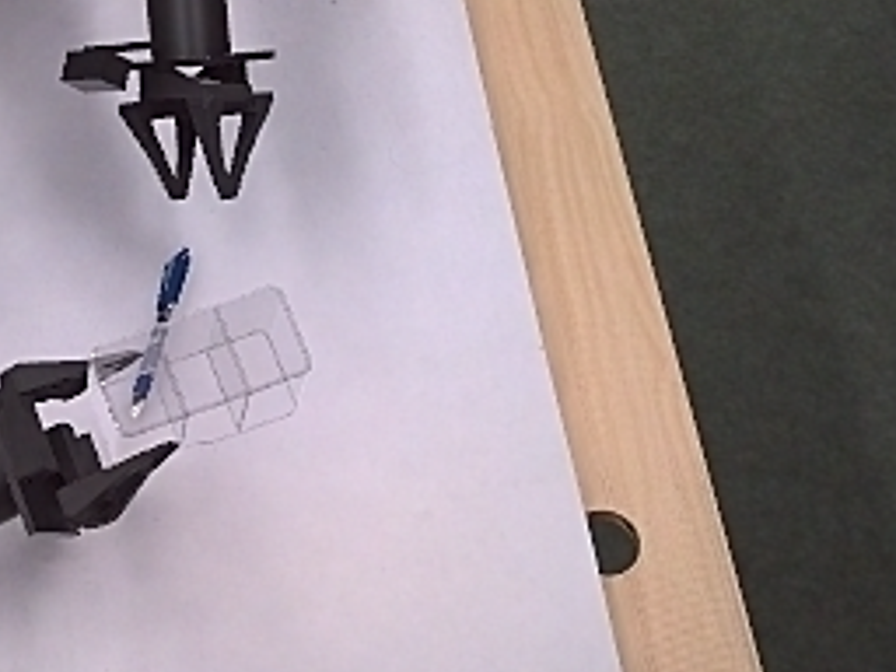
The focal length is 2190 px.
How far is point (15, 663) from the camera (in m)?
1.486
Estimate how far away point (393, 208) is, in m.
1.683
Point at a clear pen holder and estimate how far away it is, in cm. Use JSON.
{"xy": [229, 355], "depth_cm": 134.5}
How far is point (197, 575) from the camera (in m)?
1.517
